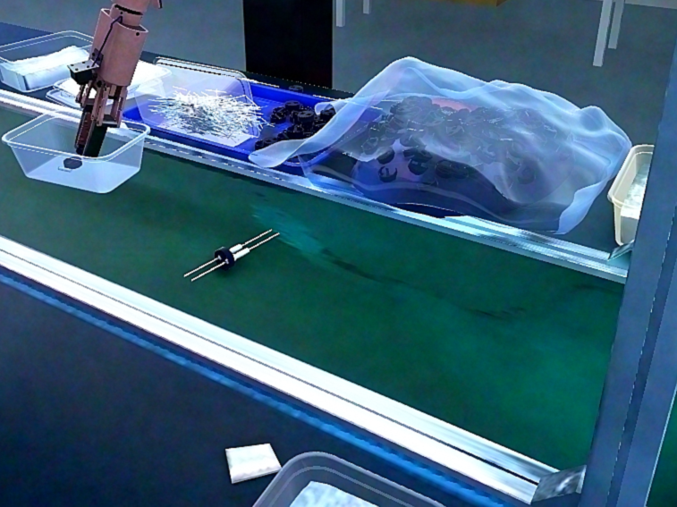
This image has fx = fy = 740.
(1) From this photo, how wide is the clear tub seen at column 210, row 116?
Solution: about 10.8 cm
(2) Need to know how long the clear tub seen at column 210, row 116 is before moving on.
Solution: about 18.1 cm
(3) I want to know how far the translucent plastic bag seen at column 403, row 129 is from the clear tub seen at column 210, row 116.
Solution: about 31.1 cm
